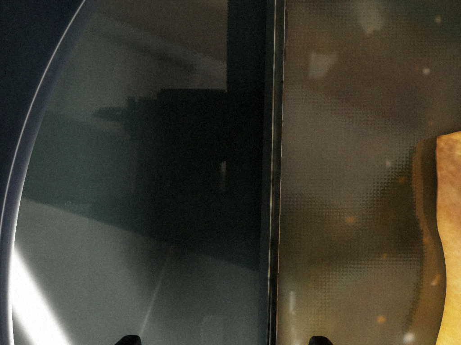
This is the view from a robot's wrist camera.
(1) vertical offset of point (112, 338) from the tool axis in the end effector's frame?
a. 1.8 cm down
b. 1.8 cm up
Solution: a
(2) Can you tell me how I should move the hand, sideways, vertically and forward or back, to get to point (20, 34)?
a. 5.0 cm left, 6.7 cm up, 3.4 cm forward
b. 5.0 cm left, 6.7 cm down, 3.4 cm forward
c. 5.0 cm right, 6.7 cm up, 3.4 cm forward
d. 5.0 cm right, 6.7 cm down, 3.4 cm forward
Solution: a
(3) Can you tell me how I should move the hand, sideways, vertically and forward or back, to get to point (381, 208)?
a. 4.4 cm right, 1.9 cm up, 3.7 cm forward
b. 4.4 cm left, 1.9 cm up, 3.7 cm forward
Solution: a
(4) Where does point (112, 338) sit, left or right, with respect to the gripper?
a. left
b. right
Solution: a
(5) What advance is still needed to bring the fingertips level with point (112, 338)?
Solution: 2.4 cm
